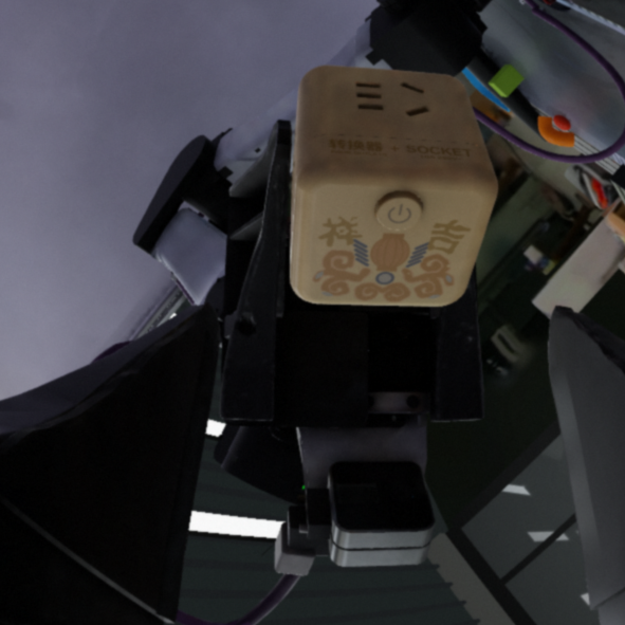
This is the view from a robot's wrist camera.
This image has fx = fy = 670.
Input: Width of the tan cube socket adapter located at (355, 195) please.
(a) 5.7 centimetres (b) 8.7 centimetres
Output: a
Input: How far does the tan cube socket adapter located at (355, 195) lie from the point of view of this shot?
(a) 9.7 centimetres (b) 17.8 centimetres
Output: b
